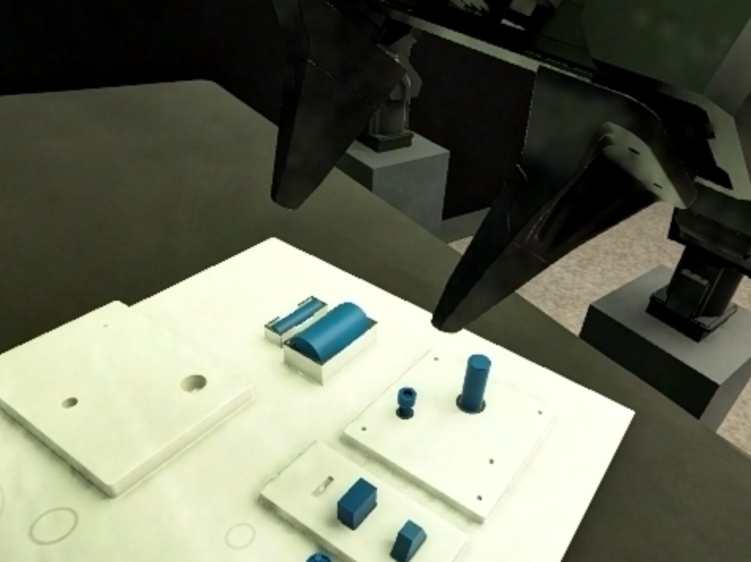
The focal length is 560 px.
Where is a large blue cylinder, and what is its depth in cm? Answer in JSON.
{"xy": [316, 341], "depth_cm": 40.2}
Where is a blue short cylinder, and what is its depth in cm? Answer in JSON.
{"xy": [472, 375], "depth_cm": 37.7}
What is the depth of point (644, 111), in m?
0.112
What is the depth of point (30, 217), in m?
0.551
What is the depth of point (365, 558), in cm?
30.4
